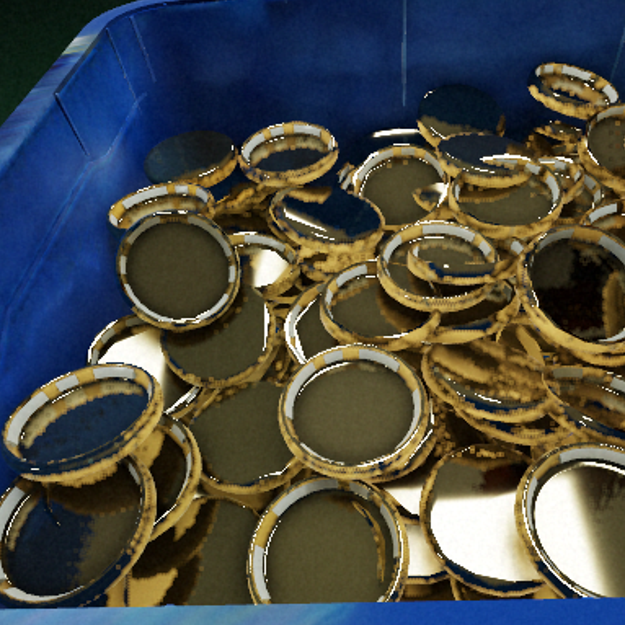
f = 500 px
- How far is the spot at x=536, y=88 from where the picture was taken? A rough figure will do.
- about 35 centimetres
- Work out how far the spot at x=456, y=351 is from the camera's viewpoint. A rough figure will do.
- about 25 centimetres
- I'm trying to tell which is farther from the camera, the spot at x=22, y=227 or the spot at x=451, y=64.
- the spot at x=451, y=64
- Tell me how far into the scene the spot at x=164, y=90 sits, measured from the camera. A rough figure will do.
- about 41 centimetres
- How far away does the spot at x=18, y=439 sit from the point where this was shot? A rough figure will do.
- about 22 centimetres
